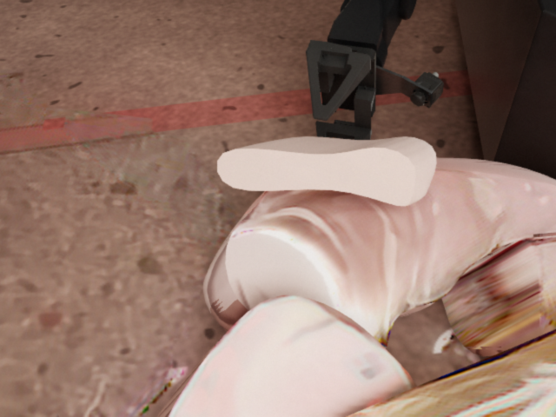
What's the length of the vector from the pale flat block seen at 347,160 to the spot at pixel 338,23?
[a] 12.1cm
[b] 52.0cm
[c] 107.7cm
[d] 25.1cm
[d]
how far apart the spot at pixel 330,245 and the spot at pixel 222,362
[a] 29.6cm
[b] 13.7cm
[b]
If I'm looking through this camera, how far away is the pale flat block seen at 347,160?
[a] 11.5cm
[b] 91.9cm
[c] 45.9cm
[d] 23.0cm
[c]
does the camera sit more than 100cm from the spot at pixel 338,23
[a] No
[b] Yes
[a]
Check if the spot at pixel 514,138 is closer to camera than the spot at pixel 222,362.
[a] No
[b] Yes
[a]
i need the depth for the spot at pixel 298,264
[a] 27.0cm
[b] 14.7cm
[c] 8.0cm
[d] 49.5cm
[d]
